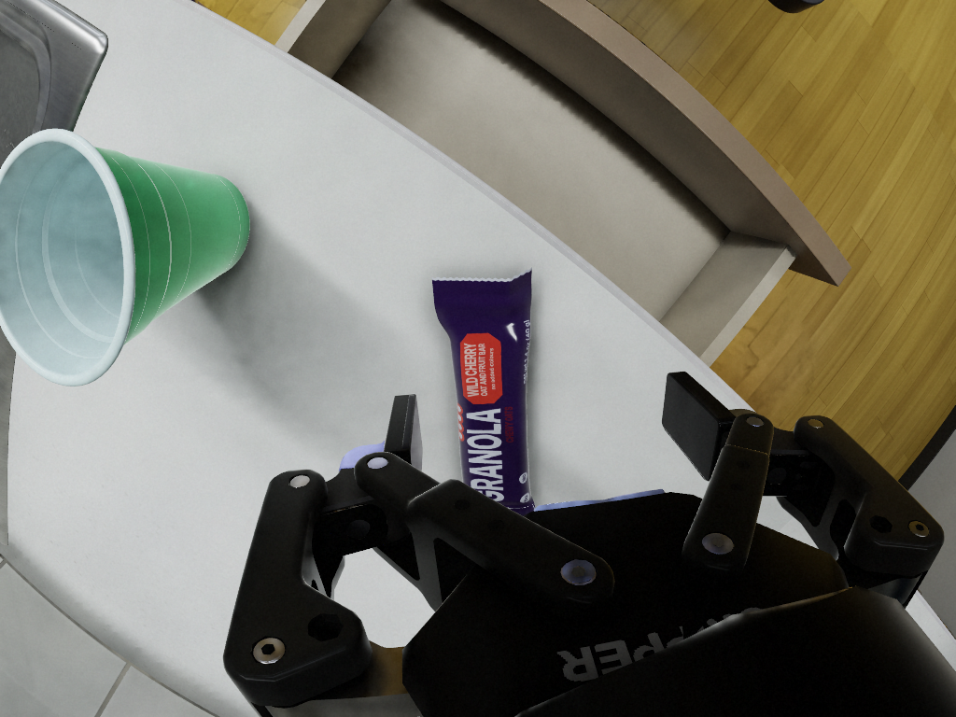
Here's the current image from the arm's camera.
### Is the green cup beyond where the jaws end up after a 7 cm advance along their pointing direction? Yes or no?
No

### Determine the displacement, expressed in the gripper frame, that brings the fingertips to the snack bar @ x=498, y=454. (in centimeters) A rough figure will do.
Left by 1 cm, down by 6 cm, forward by 6 cm

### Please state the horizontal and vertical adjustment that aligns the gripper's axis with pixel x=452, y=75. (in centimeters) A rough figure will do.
Left by 2 cm, up by 16 cm

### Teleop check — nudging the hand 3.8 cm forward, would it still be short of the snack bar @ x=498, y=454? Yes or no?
Yes

